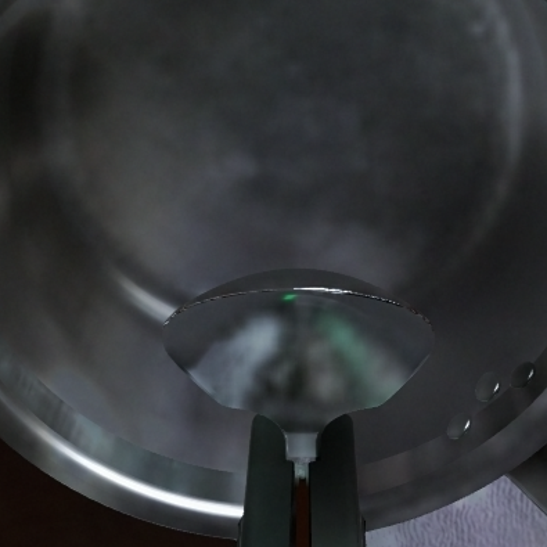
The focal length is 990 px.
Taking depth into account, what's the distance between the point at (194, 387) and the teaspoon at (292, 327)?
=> 0.156 metres
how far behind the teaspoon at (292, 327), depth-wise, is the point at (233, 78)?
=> 0.141 metres
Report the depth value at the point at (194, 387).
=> 0.273 metres
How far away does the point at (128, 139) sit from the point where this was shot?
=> 0.272 metres
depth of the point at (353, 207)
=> 0.278 metres
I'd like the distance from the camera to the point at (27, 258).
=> 0.255 metres
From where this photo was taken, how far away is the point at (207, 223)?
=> 0.282 metres
